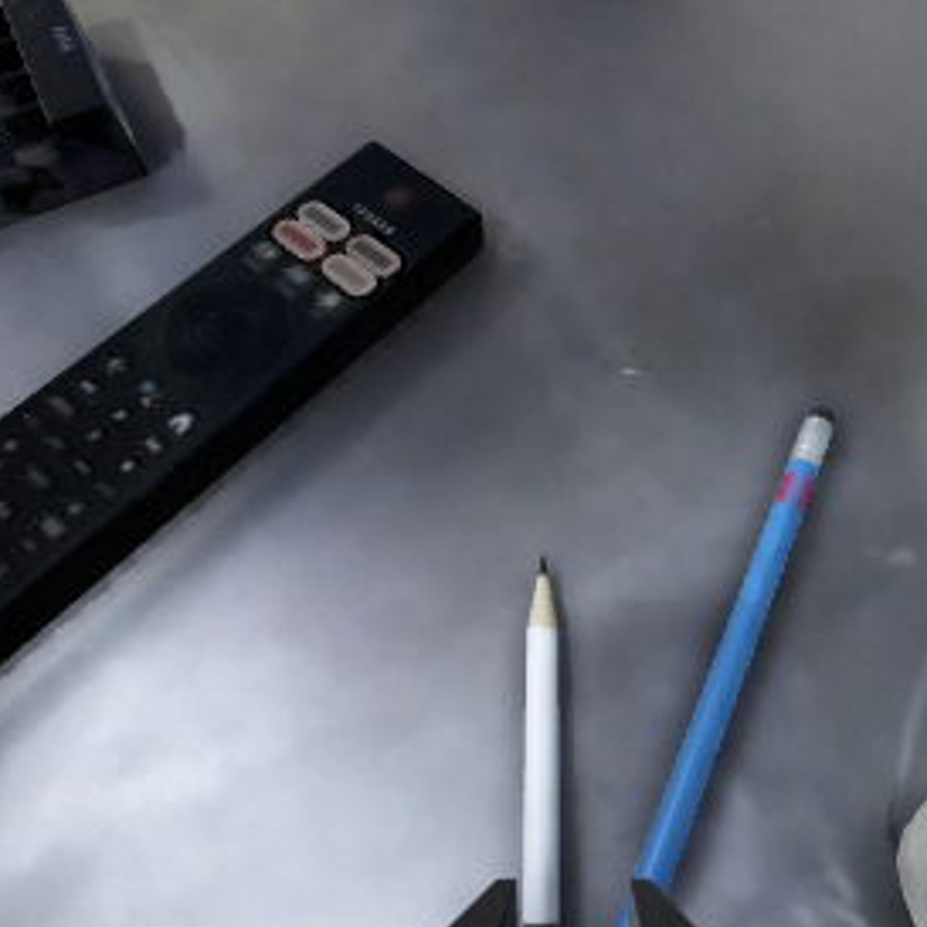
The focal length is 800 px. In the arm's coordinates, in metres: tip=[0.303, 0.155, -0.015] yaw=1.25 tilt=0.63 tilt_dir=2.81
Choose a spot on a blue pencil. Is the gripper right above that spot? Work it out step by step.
Blue pencil: at (660, 860)
Where the gripper would land: (572, 909)
Gap right in the picture ≈ 0.018 m
Gap up in the picture ≈ 0.009 m
Picture right, in the arm's axes = (cos(yaw), sin(yaw)) = (cos(1.25), sin(1.25)) = (0.315, 0.949)
Picture up, in the arm's axes = (-sin(yaw), cos(yaw)) = (-0.949, 0.315)
Move = gap right × picture right + gap up × picture up = 0.018 × (0.315, 0.949) + 0.009 × (-0.949, 0.315) = (-0.003, 0.020) m
Target = tip + move = (0.303, 0.155) + (-0.003, 0.020) = (0.300, 0.175) m
Length of the move = √((-0.003)² + 0.020²) = 0.02022 m
Lined up (within 0.02 m)? 0.02022 ≥ 0.02, so no
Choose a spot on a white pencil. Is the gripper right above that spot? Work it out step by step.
White pencil: at (538, 694)
Where the gripper would land: (572, 909)
Gap right in the picture ≈ -0.008 m
Gap up in the picture ≈ 0.043 m
Picture right, in the arm's axes = (cos(yaw), sin(yaw)) = (cos(1.25), sin(1.25)) = (0.315, 0.949)
Picture up, in the arm's axes = (-sin(yaw), cos(yaw)) = (-0.949, 0.315)
Move = gap right × picture right + gap up × picture up = -0.008 × (0.315, 0.949) + 0.043 × (-0.949, 0.315) = (-0.043, 0.006) m
Target = tip + move = (0.303, 0.155) + (-0.043, 0.006) = (0.260, 0.161) m
Length of the move = √((-0.043)² + 0.006²) = 0.043 m
Lined up (within 0.02 m)? 0.043 ≥ 0.02, so no
